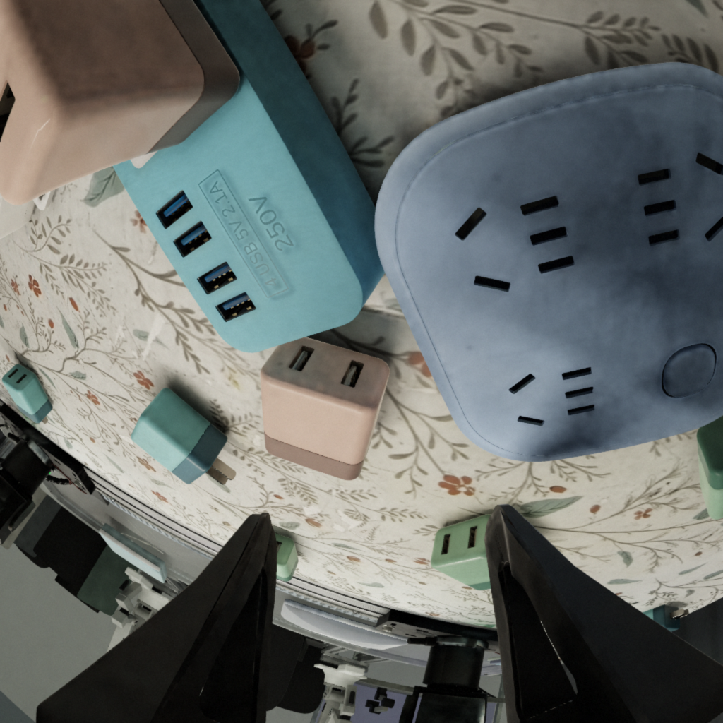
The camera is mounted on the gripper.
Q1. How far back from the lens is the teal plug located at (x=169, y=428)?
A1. 6.7 inches

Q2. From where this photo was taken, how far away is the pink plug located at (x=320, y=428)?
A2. 4.9 inches

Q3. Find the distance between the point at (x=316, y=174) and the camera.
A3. 2.9 inches

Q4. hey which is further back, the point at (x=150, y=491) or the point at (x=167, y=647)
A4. the point at (x=150, y=491)

